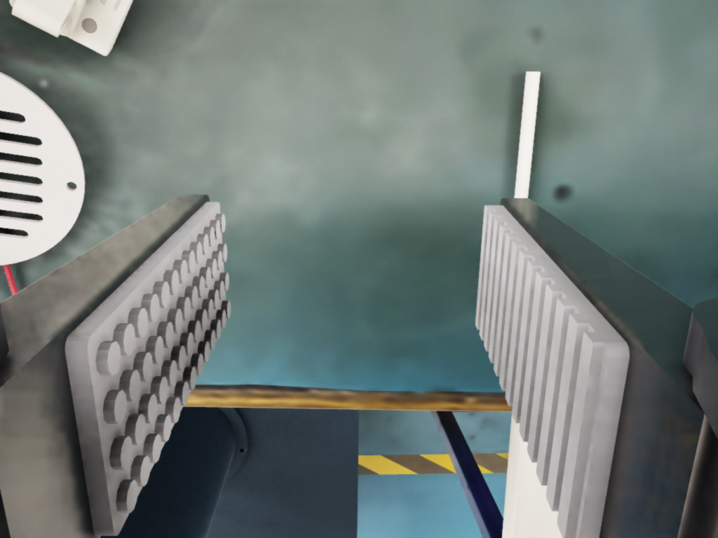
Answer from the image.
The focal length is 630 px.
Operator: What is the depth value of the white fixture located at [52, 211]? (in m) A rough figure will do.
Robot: 0.25 metres
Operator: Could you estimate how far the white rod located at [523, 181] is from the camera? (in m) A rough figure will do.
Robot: 0.25 metres
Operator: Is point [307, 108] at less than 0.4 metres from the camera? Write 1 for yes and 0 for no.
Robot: 1
